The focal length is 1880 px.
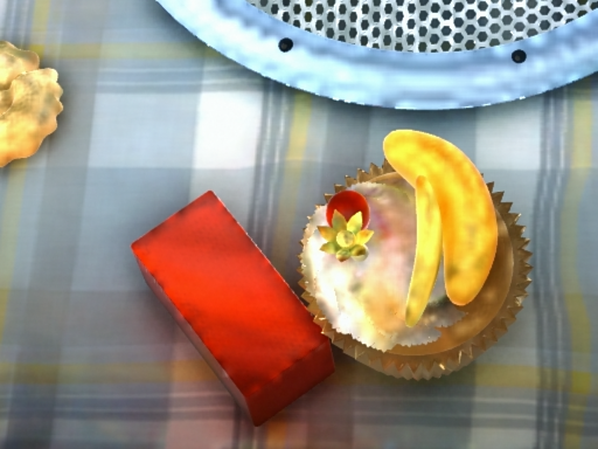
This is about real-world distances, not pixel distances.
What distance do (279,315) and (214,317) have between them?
19 mm

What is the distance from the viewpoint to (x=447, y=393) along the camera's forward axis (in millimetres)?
556

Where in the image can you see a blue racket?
[327, 61]

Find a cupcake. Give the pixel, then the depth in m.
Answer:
(411,292), 0.502 m

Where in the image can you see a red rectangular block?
[224, 305]

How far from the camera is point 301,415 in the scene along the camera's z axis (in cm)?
55.8

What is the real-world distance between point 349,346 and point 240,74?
0.118 meters

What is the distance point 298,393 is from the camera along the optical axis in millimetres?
555

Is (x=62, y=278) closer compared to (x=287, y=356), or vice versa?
(x=287, y=356)

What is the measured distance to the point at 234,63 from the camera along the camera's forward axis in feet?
1.996

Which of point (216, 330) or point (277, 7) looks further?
point (277, 7)

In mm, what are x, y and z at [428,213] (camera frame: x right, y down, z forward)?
(35, -3, 505)

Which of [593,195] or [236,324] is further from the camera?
[593,195]

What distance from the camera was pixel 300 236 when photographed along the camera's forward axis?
581mm

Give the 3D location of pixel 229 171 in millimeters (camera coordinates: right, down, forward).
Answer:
(-22, -17, 593)

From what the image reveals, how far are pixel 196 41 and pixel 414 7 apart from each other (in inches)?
2.82

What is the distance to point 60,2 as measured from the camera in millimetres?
625

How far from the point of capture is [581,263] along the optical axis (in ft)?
1.866

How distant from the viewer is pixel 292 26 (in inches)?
23.47

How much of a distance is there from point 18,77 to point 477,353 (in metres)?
0.177
